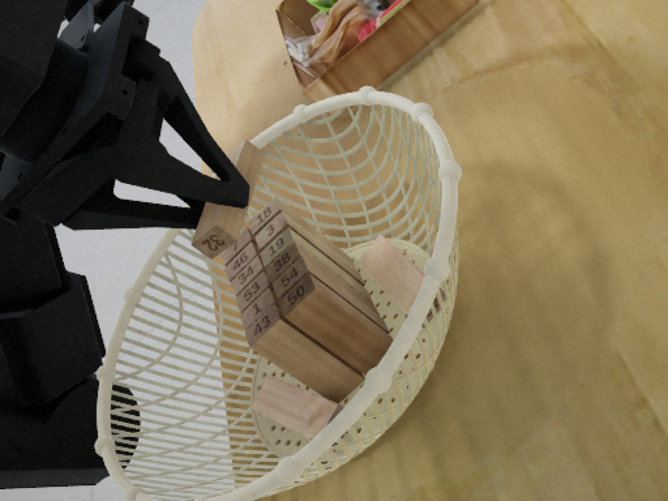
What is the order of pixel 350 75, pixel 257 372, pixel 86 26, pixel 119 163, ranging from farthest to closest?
pixel 350 75 → pixel 257 372 → pixel 86 26 → pixel 119 163

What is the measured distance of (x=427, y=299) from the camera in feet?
1.344

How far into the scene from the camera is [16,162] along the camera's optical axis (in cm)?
45.5

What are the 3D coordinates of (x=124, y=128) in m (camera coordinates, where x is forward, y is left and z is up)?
(0.421, 0.090, 0.052)

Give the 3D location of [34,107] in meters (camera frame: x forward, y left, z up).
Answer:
(0.413, 0.126, 0.060)

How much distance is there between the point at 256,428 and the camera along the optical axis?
0.552m

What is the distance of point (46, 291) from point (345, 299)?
13.79 inches

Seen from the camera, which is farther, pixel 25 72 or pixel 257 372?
pixel 257 372

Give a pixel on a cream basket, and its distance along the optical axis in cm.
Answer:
(379, 403), 50.2 cm

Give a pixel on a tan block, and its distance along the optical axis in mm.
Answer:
(299, 415), 512 mm

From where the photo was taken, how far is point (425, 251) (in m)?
0.536

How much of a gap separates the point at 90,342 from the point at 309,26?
1.012ft

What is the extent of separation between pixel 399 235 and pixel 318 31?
26.0 cm

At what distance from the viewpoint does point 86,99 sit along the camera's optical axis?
40.9 cm

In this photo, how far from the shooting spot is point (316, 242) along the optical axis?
1.767 ft

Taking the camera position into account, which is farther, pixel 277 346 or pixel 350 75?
pixel 350 75

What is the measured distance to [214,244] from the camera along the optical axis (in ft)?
1.561

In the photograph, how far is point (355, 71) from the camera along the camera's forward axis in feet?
2.183

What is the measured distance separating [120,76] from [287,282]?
0.137 metres

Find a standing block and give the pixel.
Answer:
(304, 299)
